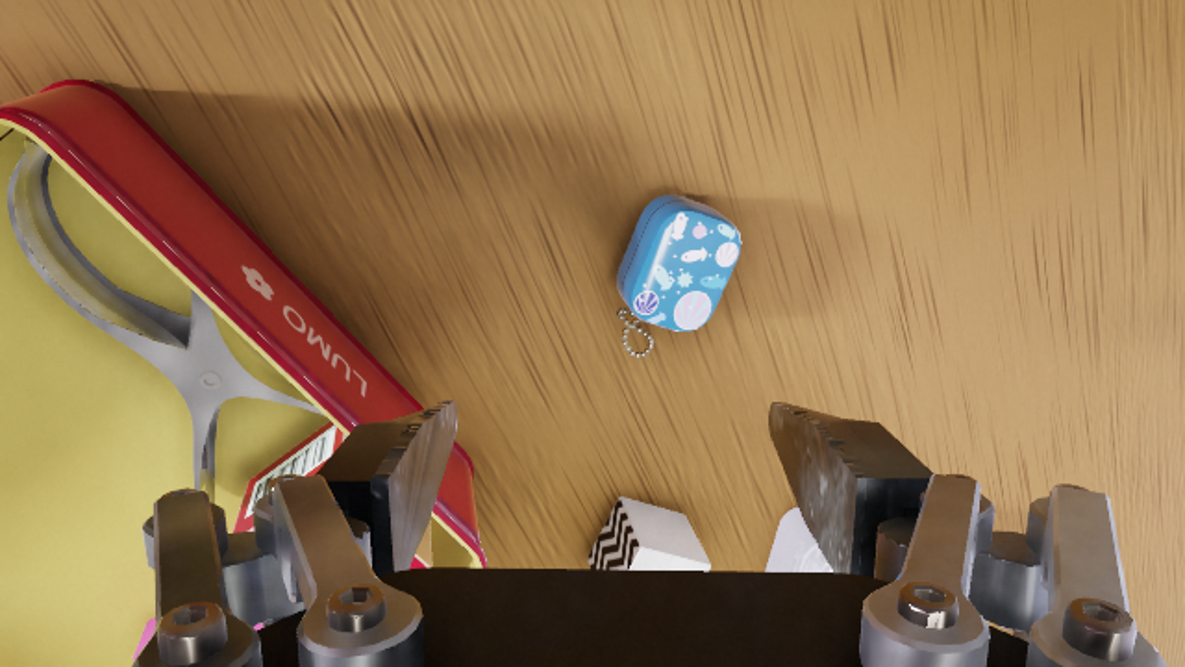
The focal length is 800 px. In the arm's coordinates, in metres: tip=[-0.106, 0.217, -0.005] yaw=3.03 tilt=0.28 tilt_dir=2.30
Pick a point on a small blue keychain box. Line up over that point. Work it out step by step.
Small blue keychain box: at (674, 282)
Going straight down, the gripper lands at: (549, 278)
Gap right in the picture ≈ 0.037 m
Gap up in the picture ≈ 0.003 m
Picture right, in the arm's axes = (cos(yaw), sin(yaw)) = (cos(3.03), sin(3.03)) = (-0.994, 0.111)
Picture up, in the arm's axes = (-sin(yaw), cos(yaw)) = (-0.111, -0.994)
Move = gap right × picture right + gap up × picture up = 0.037 × (-0.994, 0.111) + 0.003 × (-0.111, -0.994) = (-0.037, 0.001) m
Goal = tip + move = (-0.106, 0.217) + (-0.037, 0.001) = (-0.143, 0.218) m
Distance to move = √((-0.037)² + 0.001²) = 0.037 m
Lined up already (within 0.02 m)? 0.037 ≥ 0.02, so no
